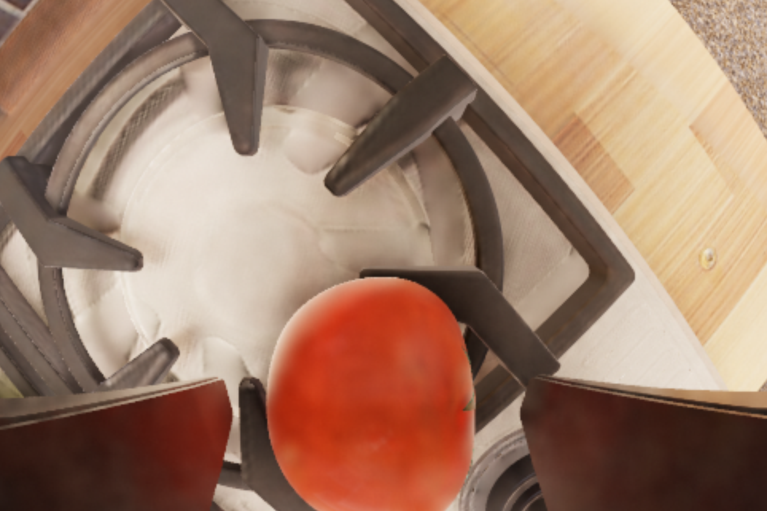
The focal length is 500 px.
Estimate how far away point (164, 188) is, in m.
0.115
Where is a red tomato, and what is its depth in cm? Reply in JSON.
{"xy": [398, 365], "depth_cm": 8.2}
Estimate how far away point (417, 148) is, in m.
0.121
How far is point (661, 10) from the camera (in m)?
0.129
